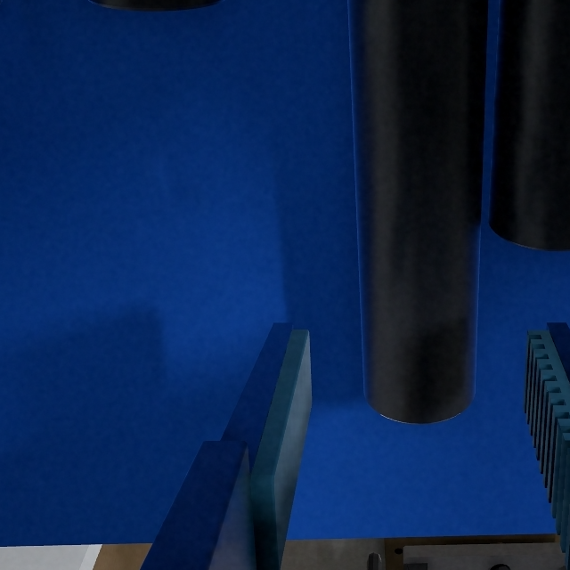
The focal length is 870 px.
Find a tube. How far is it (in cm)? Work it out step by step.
Position in the image: (409, 306)
Endpoints: (356, 212), (480, 212)
Size in the image = 480 − 356 = 124 px
Actual size ≈ 2.4 cm
Distance = focal length × actual size / size in the image = 870 × 2.4 / 124 = 16.8 cm
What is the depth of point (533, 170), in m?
0.159
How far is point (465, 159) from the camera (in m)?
0.160
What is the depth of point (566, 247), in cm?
16.5
